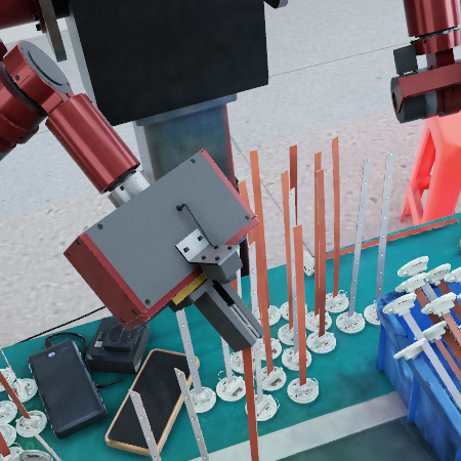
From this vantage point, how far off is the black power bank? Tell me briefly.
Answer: Roughly 33.1in from the viewpoint.
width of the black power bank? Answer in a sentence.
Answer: I'd estimate 2.9in.
